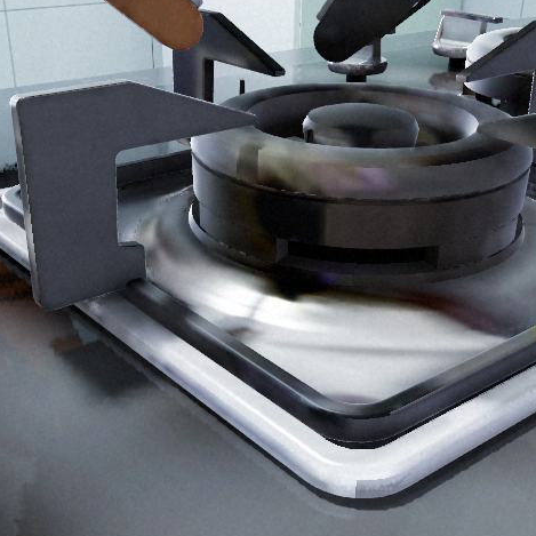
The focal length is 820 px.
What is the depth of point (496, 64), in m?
0.29
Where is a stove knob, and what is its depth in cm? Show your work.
Position in the image: (465, 24)
Edge pixels: (461, 68), (470, 12)
Size in the image = √((470 − 461)² + (68 − 12)²) = 57 px
Actual size ≈ 3.4 cm
Distance from the camera = focal length × actual size ÷ size in the image = 820 × 3.4 ÷ 57 = 48.9 cm
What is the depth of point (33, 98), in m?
0.19
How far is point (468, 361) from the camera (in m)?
0.19
